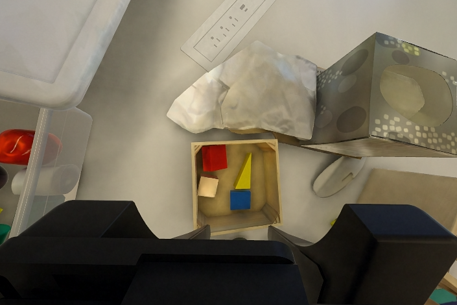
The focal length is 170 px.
[INFO] TCP to the crumpled sheet located at (254,87) along tool axis (centimetres): 17
[INFO] TCP to the blue block located at (244,201) along tool axis (centimetres): 13
[INFO] TCP to the red toy located at (212,152) along tool axis (centimetres): 14
[INFO] TCP to the wooden cube located at (209,187) along tool axis (centimetres): 12
[INFO] TCP to the yellow block located at (241,182) along tool axis (centimetres): 13
